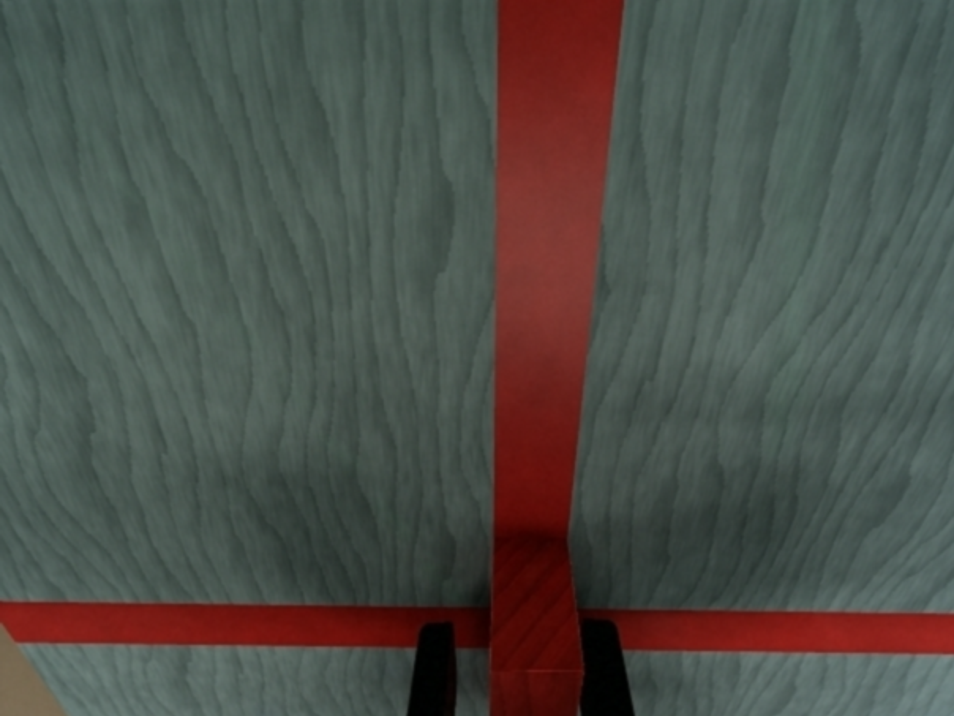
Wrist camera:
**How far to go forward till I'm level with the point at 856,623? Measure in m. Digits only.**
0.005

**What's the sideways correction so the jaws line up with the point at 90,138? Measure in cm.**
left by 5.4

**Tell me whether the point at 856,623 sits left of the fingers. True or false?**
false

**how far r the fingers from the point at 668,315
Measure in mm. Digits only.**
74

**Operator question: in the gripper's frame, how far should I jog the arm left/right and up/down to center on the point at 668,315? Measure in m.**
right by 0.021 / up by 0.071

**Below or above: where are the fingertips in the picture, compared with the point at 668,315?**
below

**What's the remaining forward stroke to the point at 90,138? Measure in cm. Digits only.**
0.5

